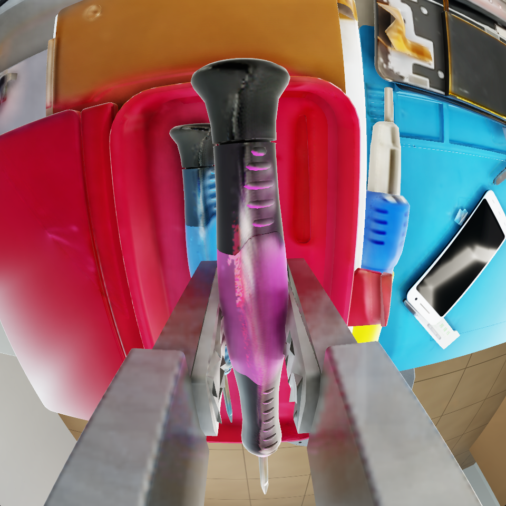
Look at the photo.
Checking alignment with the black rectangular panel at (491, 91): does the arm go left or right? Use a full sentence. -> To grasp the black rectangular panel at (491, 91), the jaws have to slide right.
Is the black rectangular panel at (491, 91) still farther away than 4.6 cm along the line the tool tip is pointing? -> Yes.
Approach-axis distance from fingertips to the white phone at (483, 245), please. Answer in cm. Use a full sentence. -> For the fingertips to be even with the white phone at (483, 245), the arm must advance 11.4 cm.
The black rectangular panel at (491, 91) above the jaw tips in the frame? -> Yes.
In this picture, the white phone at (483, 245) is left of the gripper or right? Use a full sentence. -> From the hand's current position, the white phone at (483, 245) is to the right.
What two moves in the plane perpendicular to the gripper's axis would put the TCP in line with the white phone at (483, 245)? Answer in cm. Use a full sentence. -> To center the white phone at (483, 245) on the tool axis, the gripper moves 20.5 cm to the right and 2.8 cm down.
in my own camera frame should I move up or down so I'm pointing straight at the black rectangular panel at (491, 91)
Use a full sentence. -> In image space, the end effector points at the black rectangular panel at (491, 91) after moving up.
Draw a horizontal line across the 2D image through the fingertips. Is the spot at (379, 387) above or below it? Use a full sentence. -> In the 2D image, the spot at (379, 387) is below the fingertips.
